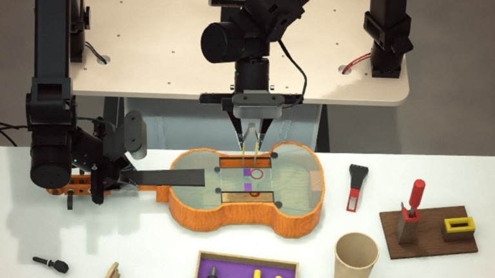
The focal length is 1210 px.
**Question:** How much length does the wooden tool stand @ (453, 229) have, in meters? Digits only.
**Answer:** 0.15

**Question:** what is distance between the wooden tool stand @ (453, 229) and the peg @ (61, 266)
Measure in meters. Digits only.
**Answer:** 0.64

